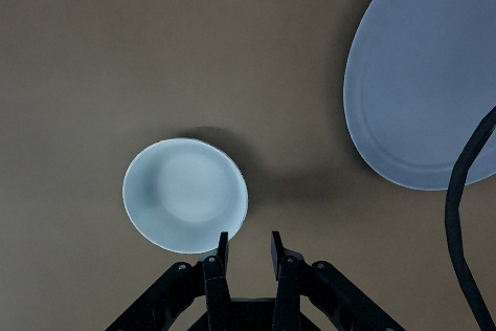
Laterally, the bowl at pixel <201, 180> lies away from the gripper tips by 5.3 cm to the left.
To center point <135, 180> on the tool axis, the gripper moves 11.4 cm to the left and 4.1 cm up.
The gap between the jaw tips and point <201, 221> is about 9.0 cm.
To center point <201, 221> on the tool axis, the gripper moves 5.6 cm to the left and 1.8 cm down.
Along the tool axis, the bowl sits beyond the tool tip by 6.8 cm.
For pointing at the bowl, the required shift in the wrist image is up.
